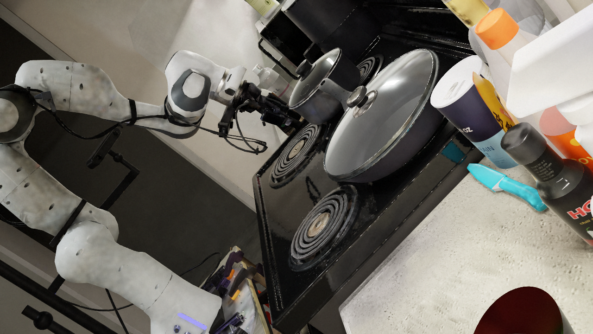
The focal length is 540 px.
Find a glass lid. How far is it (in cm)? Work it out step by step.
Location: (368, 112)
Opposite edges: (326, 173), (428, 50)
Span in pixels = √((428 − 326)² + (173 − 50)²) = 160 px
Actual span ≈ 26.4 cm
Distance from the camera = focal length × actual span / span in pixels = 540 × 26.4 / 160 = 89.1 cm
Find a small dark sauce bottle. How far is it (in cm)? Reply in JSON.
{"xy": [526, 150], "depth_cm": 48.9}
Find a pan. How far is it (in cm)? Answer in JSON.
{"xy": [419, 136], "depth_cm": 81.3}
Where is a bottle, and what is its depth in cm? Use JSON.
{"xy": [505, 35], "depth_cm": 47.3}
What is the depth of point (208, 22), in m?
2.274
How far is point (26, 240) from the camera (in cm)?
262.4
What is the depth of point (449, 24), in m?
0.955
